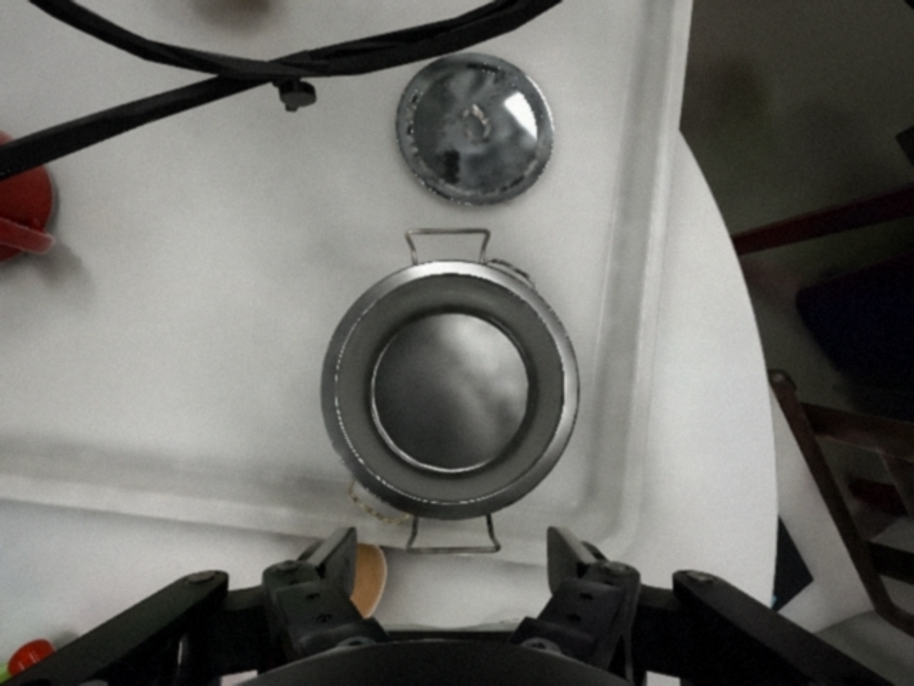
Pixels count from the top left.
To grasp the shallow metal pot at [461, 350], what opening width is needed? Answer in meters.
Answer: 0.099 meters
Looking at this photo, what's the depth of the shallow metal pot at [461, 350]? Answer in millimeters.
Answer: 206 millimeters
